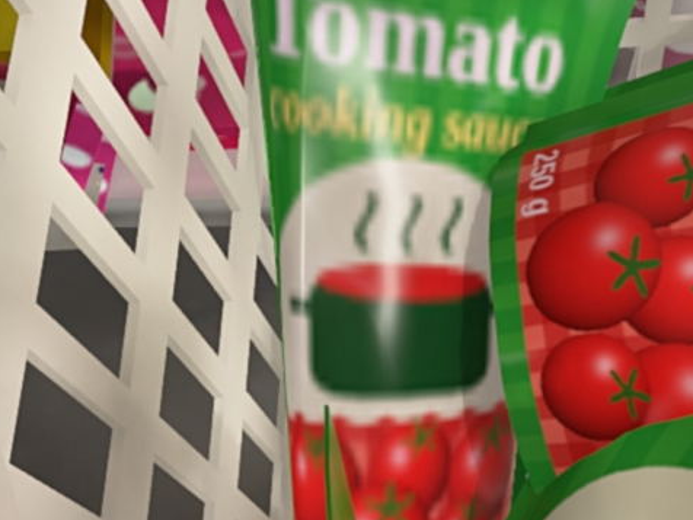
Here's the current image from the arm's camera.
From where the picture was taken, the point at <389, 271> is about 24.5 cm away.
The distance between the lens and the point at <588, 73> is 27.2 cm.
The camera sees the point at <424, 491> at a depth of 25.0 cm.
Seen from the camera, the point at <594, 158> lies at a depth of 23.7 cm.
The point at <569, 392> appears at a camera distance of 22.6 cm.
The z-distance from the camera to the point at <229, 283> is 21.2 cm.
